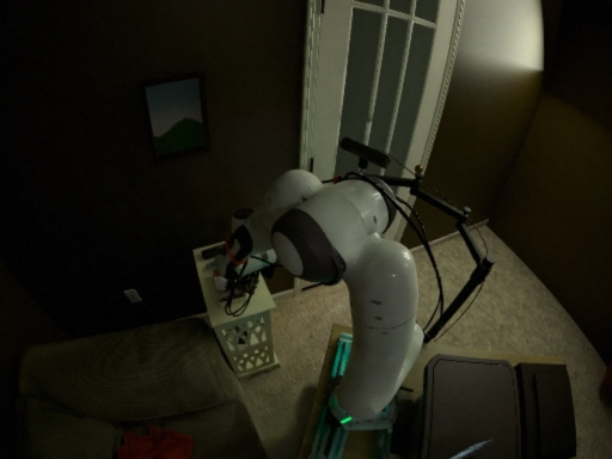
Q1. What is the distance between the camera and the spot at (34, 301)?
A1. 1.008 m

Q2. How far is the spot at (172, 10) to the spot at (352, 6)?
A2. 0.673 m

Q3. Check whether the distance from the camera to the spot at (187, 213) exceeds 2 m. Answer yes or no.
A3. No

